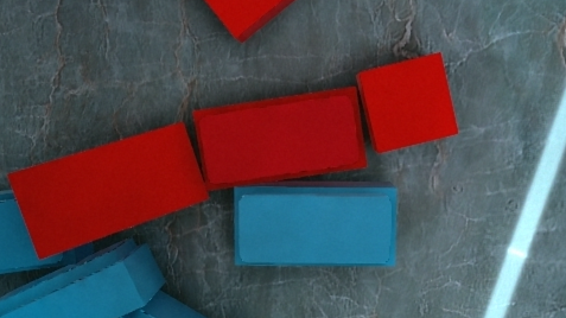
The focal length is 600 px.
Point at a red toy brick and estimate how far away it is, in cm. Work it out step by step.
Pixel: (137, 190)
Edges: (23, 217), (194, 155)
Span in the image = sqrt((194 - 23)**2 + (217 - 155)**2) = 182 px
Actual span ~ 6.3 cm
Depth = focal length * actual span / span in the image = 600 * 6.3 / 182 = 20.8 cm
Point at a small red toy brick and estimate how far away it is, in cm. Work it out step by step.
Pixel: (396, 113)
Edges: (364, 113), (449, 93)
Span in the image = sqrt((449 - 364)**2 + (113 - 93)**2) = 87 px
Actual span ~ 3.3 cm
Depth = focal length * actual span / span in the image = 600 * 3.3 / 87 = 22.8 cm
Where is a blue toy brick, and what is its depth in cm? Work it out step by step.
Pixel: (275, 224)
Edges: (234, 223), (396, 223)
Span in the image = 396 - 234 = 162 px
Actual span ~ 6.2 cm
Depth = focal length * actual span / span in the image = 600 * 6.2 / 162 = 23.0 cm
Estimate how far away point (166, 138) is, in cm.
22.7
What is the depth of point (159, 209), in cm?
22.5
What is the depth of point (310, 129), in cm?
22.5
